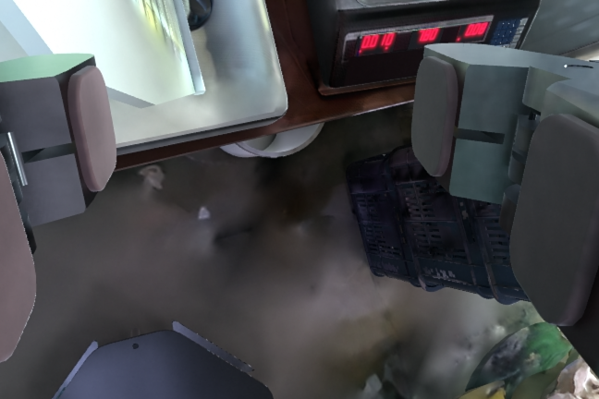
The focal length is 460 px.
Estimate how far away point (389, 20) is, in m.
0.592
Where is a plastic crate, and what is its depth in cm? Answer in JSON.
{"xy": [455, 236], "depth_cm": 104.0}
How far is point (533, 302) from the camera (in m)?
0.073
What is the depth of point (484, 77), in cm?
10.4
